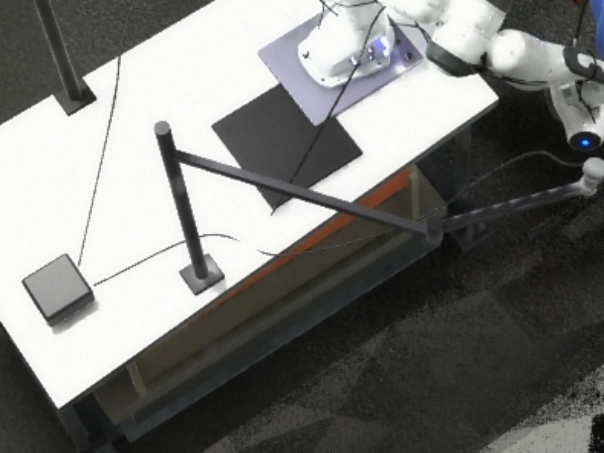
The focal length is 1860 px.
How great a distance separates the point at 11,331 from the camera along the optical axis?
403.2 centimetres

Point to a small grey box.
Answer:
(58, 282)

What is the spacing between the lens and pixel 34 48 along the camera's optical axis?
5221 mm

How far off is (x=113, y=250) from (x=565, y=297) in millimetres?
1298

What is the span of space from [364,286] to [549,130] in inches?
27.22

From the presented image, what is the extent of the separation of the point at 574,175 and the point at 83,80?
1.409m

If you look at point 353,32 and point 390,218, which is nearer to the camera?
point 390,218

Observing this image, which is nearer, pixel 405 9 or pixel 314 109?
pixel 405 9

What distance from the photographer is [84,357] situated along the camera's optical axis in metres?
3.995

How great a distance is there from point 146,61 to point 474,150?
109.1cm

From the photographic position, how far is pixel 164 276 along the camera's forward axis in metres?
4.066

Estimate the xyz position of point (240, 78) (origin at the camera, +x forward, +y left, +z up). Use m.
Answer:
(4.268, 0.141, 0.339)

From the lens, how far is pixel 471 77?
4.232 m

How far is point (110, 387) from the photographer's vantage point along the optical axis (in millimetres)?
4476

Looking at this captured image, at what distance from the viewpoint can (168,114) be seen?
4.240m

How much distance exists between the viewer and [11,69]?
5195 mm

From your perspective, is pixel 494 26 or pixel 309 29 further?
pixel 309 29

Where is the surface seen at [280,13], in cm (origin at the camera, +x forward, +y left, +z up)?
(433.8, 5.0, 49.9)
